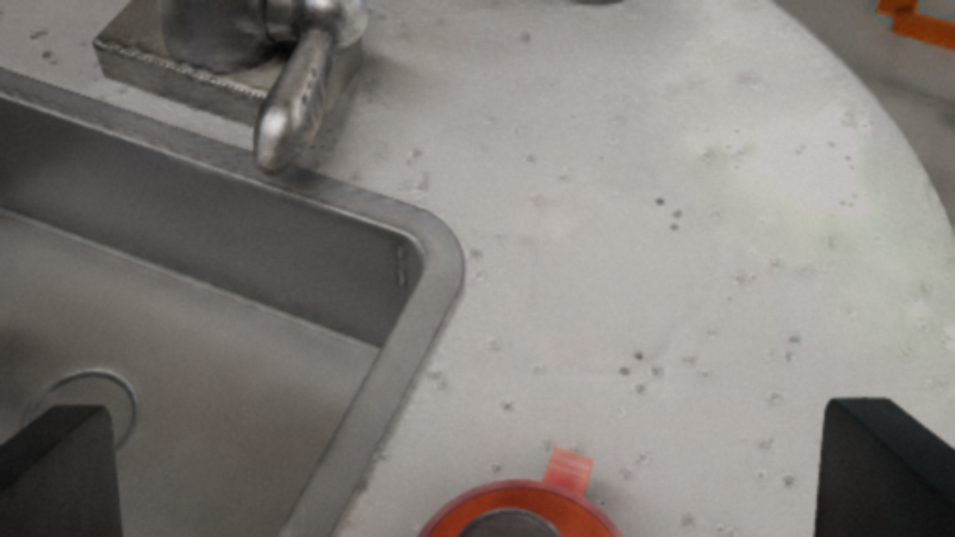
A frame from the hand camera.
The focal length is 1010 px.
1. How far does the tap lever located at <293, 94> sit to either side of the jaws (mm)? Positive means right.
-60
2. If I'm the end effector, what's the offset to the point at <278, 493> from my fingertips (mm)? Use signs: + is right and up and forward.
(-70, -98, +214)
3. Lateral offset direction of the point at <213, 414> relative to the TCP: left or right?
left
4. How far are you from the point at <258, 334>? Measure from the fingertips. [mm]
282
5. Along the tool's pointing axis, how far past the tip is the tap lever located at <293, 94> (mm)?
216
6. quick one: wrist camera frame, up or down for the fingers to point at the tap lever located at <293, 94>
up
